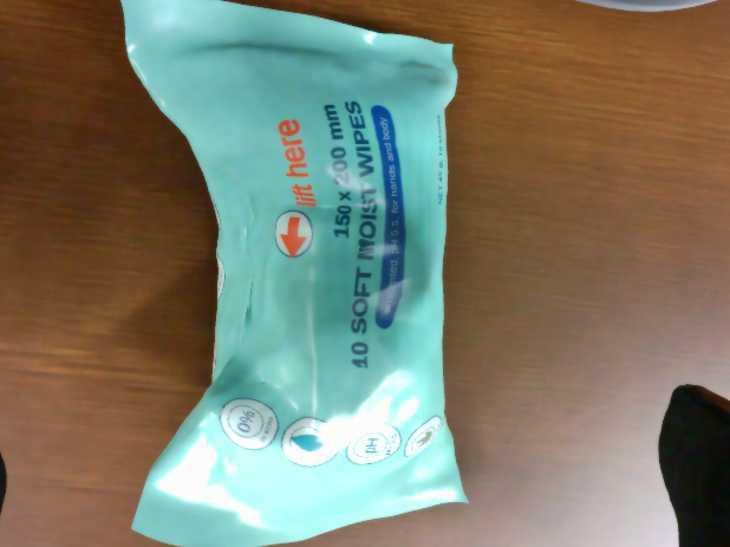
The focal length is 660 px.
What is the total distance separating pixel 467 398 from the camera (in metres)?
0.184

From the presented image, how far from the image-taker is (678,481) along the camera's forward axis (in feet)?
0.310

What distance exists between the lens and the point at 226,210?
15.7 cm

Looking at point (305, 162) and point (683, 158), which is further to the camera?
point (683, 158)

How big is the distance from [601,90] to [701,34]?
3.3 cm

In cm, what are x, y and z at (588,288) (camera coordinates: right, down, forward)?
(6.3, 0.4, 18.6)

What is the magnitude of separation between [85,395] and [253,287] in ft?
0.204

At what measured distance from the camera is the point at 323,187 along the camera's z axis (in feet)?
0.449

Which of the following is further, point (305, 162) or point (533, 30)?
point (533, 30)

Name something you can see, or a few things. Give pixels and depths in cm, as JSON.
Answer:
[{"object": "mint green packet", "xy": [346, 167], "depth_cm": 13.6}]

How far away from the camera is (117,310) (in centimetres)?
17.9

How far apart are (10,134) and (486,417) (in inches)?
5.94

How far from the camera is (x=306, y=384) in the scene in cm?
14.3

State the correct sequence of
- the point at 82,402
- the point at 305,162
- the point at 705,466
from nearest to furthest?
the point at 705,466 < the point at 305,162 < the point at 82,402

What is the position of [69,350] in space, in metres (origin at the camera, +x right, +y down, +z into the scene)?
(-0.080, 0.021, 0.178)

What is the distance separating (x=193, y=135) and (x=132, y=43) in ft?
0.066

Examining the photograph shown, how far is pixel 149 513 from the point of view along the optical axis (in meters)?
0.137

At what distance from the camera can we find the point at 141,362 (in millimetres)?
179
